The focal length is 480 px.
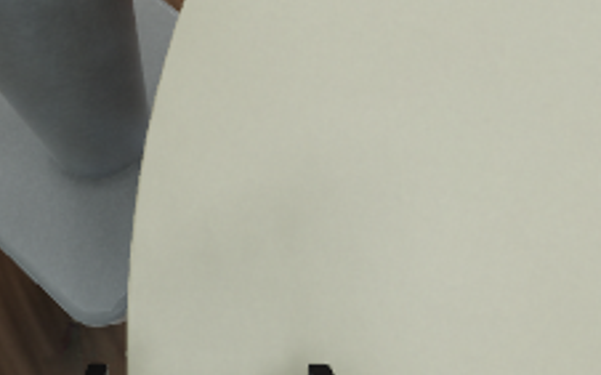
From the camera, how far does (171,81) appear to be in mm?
229

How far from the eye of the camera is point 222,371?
20.1 centimetres

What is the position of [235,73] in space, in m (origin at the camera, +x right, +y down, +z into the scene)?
(-0.034, -0.055, 0.238)

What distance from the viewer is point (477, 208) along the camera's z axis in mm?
248

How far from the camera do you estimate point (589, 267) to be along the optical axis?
25.3 centimetres

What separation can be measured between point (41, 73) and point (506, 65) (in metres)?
0.328

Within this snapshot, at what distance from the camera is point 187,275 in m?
0.208

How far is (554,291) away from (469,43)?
11.8 centimetres

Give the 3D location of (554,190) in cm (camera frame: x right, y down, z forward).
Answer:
(10.3, 0.3, 25.9)

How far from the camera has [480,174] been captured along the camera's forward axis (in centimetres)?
25.3

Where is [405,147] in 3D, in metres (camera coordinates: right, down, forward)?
(0.042, -0.017, 0.248)

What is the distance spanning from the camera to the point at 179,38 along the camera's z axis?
0.774 ft

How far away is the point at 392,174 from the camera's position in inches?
9.57

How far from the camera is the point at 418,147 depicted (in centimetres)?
25.0
